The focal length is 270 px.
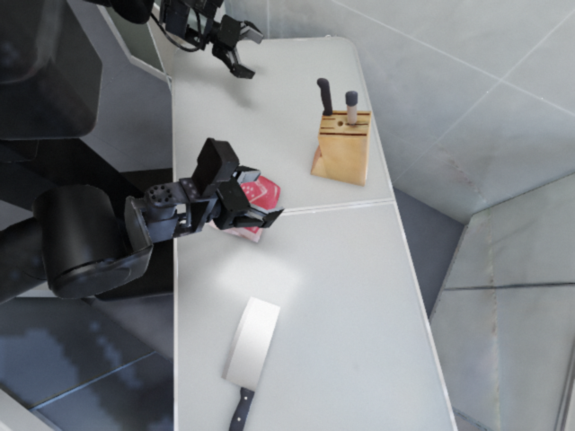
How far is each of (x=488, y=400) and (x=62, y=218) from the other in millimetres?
1082

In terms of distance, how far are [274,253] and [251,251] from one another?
0.197ft

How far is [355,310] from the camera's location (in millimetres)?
656

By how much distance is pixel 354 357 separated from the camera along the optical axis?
62.3 centimetres

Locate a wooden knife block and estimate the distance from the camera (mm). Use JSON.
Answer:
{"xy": [335, 145], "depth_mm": 594}

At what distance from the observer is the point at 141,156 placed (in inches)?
59.28

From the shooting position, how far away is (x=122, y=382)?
31.08 inches

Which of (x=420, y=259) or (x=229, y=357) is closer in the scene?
(x=229, y=357)

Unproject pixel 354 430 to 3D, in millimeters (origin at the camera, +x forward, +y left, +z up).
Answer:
(579, -145, -465)

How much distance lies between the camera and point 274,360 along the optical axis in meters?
0.612

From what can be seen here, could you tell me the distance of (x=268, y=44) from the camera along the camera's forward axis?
887mm

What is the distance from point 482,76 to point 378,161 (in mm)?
431

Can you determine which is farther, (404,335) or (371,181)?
(371,181)

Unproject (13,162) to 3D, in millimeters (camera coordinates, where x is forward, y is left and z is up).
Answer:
(491, 503, 96)

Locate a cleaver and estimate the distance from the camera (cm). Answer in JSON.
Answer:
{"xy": [243, 345], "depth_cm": 61.1}

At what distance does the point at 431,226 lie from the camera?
1.487 meters

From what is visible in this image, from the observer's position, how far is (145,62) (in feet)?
5.268

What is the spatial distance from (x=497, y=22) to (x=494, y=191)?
728 millimetres

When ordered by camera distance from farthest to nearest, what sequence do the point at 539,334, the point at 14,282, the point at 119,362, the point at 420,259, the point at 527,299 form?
1. the point at 420,259
2. the point at 119,362
3. the point at 527,299
4. the point at 539,334
5. the point at 14,282
